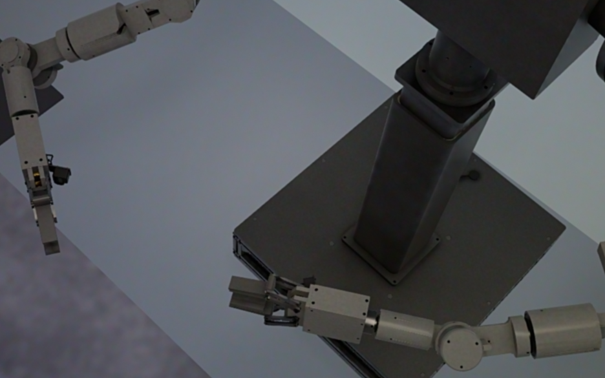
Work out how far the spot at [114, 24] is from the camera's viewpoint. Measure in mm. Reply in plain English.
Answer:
1324 millimetres or so.
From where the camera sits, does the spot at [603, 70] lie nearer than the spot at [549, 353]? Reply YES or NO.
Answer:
YES
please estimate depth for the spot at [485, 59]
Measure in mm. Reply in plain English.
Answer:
I'd say 1150 millimetres.
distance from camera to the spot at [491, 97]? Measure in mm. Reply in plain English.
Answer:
Approximately 1332 millimetres.
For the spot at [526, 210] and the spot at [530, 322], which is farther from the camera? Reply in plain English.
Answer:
Probably the spot at [526, 210].
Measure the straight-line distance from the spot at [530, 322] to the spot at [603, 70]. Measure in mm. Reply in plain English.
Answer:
About 397 millimetres apart.
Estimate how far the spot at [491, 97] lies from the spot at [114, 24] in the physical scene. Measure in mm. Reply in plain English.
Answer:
I get 643 millimetres.
